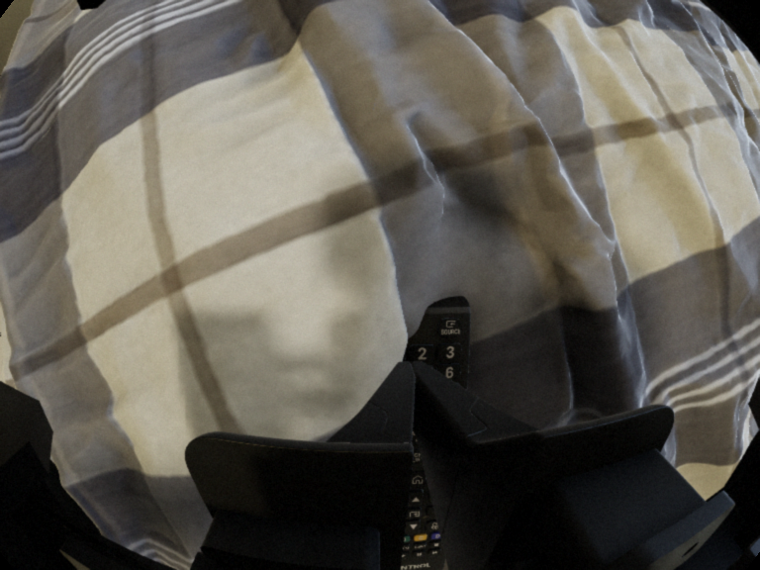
The spot at <473, 301> lies ahead of the gripper tips, along the gripper axis, by 1.3 inches.
Pointing the TCP at the spot at <473, 301> means moving it in the image up.
The camera depth at the spot at <201, 31> is 4.3 inches.
